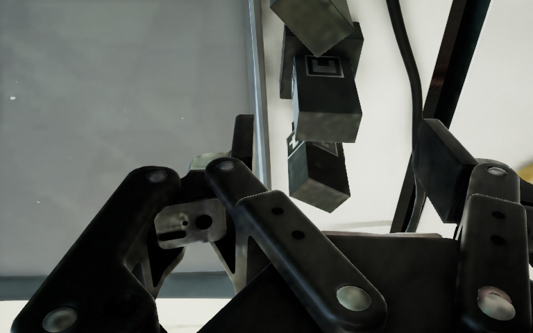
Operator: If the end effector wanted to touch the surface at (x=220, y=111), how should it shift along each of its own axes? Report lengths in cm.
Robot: 5.6 to the left, 3.9 down, 10.8 forward
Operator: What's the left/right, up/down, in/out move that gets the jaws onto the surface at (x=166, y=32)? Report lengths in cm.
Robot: 8.1 to the left, 1.5 up, 9.4 forward
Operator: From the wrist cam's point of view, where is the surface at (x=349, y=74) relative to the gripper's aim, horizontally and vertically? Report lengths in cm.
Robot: 1.7 to the right, 0.1 up
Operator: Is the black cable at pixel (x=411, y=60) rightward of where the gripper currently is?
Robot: yes
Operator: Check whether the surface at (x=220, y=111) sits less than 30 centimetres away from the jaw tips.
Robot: yes
